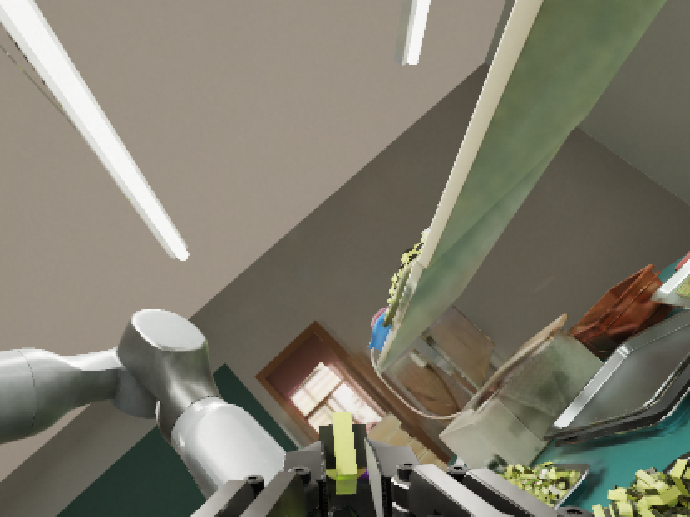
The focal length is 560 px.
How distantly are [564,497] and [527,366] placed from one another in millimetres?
462

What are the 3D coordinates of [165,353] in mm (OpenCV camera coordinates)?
(-199, 103, 594)

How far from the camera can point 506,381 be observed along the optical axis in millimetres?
1232

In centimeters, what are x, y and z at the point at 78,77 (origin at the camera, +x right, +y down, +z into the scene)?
(-36.0, -24.4, 70.5)

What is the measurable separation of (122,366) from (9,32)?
404mm

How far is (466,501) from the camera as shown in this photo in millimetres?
126

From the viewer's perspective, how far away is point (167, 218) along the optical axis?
43.83 inches

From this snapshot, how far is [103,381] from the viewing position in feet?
1.978

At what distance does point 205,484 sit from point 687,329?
0.843m

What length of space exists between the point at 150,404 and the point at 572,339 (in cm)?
98.6

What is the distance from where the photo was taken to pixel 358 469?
8.39 inches

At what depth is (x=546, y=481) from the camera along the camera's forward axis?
918 millimetres

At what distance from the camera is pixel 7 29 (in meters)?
0.586

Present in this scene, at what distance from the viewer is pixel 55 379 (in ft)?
1.730
